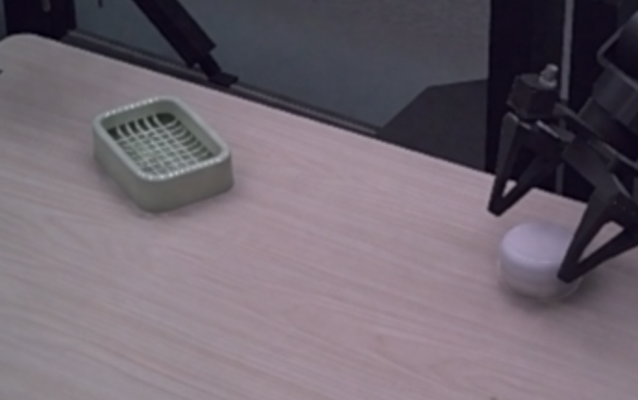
> Which is further off, the spot at (x=446, y=75) or the spot at (x=278, y=352)?
(A) the spot at (x=278, y=352)
(B) the spot at (x=446, y=75)
B
> What's nearer the camera in this picture, the spot at (x=141, y=245) or the spot at (x=233, y=93)?
(A) the spot at (x=141, y=245)
(B) the spot at (x=233, y=93)
A
> Given 0.74 meters, is the light green basket located at (x=113, y=162) nearer the camera than that?
(A) No
(B) Yes
A
